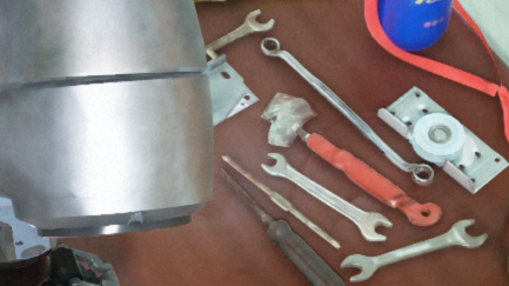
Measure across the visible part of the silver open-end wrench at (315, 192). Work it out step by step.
True span ≈ 10.7 cm
Endpoints: (271, 166), (376, 228)
Apparent span = √((376 − 271)² + (228 − 166)²) = 122 px
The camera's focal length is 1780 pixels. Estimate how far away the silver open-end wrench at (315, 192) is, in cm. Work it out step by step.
Distance = focal length × true span / apparent span = 1780 × 10.7 / 122 = 156.1 cm
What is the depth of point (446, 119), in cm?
157.5
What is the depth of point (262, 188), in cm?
154.3
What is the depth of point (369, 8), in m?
1.616
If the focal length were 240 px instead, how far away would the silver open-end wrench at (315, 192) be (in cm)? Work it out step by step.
Distance = focal length × true span / apparent span = 240 × 10.7 / 122 = 21.0 cm
